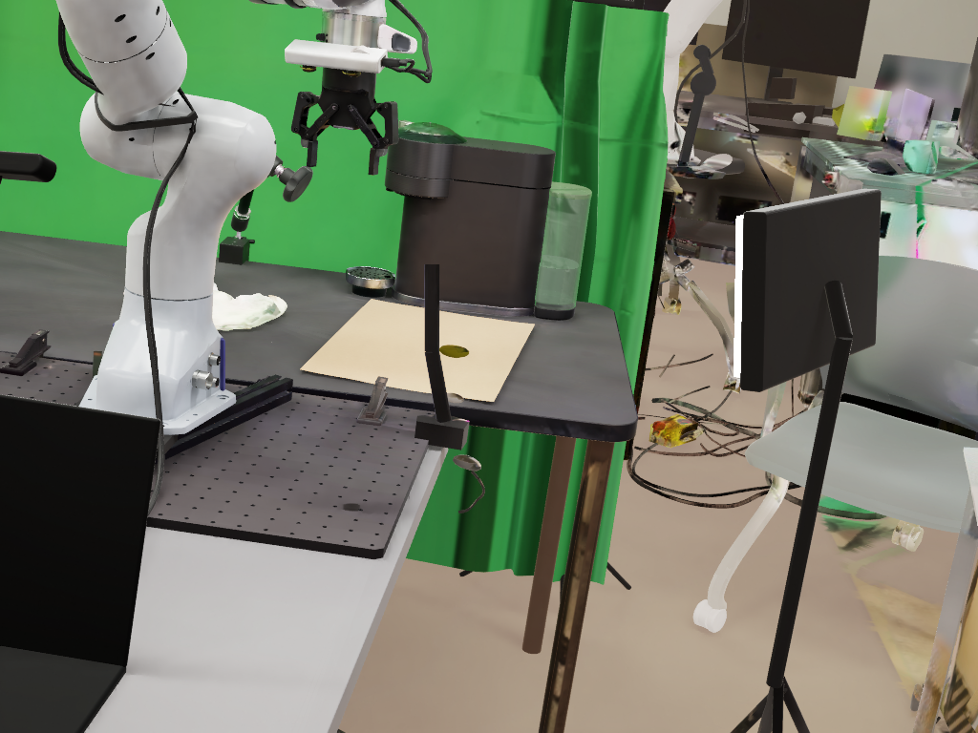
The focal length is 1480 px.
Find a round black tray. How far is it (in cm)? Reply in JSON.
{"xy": [359, 288], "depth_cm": 265.4}
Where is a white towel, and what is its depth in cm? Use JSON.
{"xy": [255, 307], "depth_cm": 241.4}
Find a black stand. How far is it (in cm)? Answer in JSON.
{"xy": [240, 220], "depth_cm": 276.9}
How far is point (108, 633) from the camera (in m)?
1.348
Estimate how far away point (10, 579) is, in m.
1.353
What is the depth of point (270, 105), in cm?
281.4
